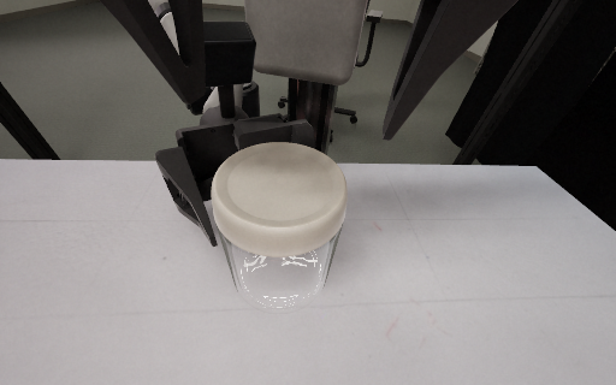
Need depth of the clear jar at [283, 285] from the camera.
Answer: 14.9 centimeters or so.
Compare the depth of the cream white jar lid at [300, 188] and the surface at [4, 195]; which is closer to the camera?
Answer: It's the cream white jar lid at [300, 188].
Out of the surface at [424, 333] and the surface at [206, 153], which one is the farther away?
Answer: The surface at [206, 153] lies farther out.
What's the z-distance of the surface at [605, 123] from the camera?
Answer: 104.8 centimeters, roughly.
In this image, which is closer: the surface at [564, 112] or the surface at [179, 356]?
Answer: The nearer one is the surface at [179, 356].
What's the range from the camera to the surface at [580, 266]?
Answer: Looks like 24.6 centimeters.
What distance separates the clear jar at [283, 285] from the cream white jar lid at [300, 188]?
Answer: approx 6.2 centimeters
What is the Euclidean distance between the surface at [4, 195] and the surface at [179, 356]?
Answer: I get 27.3 centimeters.
